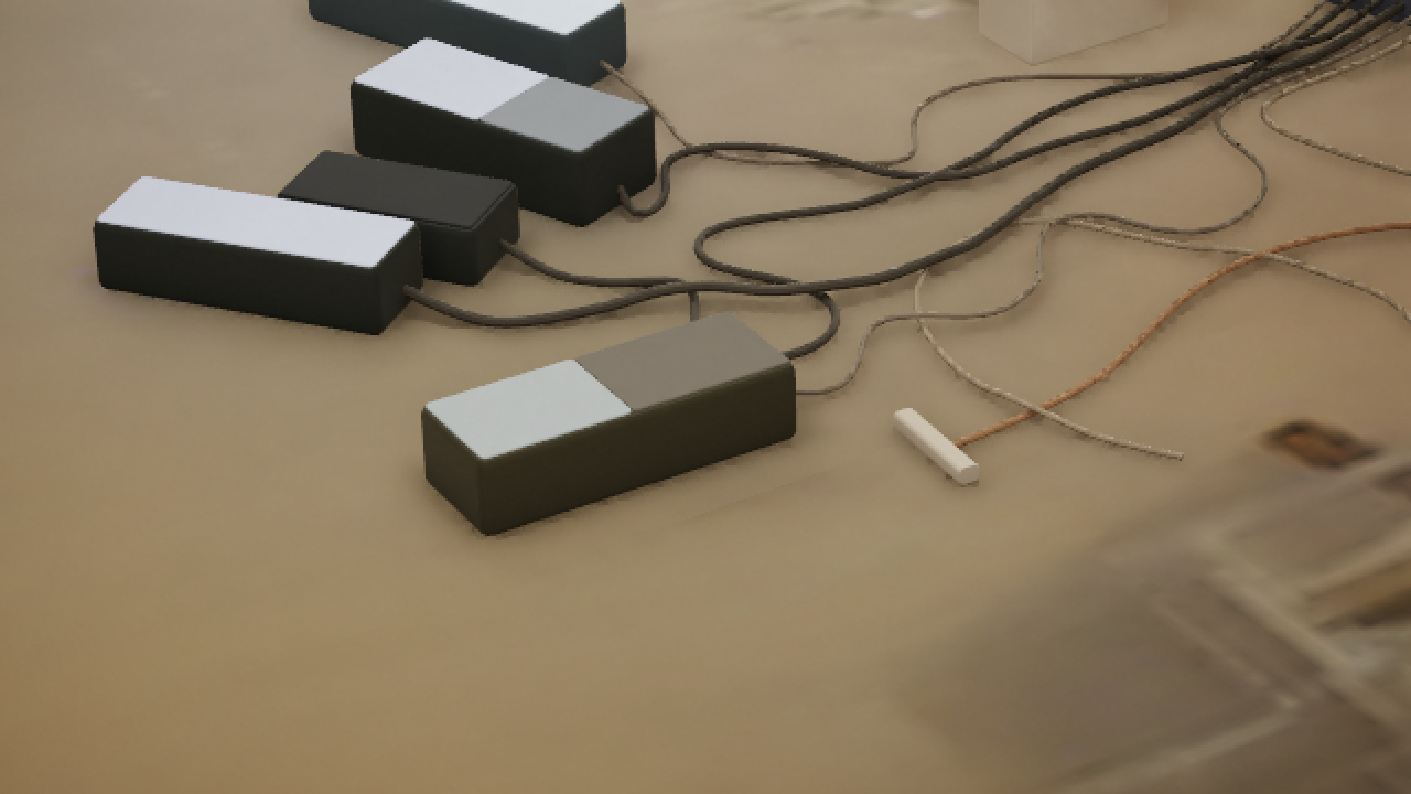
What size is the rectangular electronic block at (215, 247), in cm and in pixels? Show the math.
Physical size ~ 12.7 cm
Edge pixels: (92, 227), (423, 283)
Apparent size = sqrt((423 - 92)**2 + (283 - 227)**2) = 336 px
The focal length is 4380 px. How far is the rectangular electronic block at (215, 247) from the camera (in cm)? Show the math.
Distance from the camera = focal length * physical size / apparent size = 4380 * 12.7 / 336 = 165.6 cm
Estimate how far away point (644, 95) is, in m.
1.788
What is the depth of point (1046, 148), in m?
1.736
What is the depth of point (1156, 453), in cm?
153.7
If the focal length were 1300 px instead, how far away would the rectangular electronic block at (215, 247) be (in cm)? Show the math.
Distance from the camera = focal length * physical size / apparent size = 1300 * 12.7 / 336 = 49.1 cm
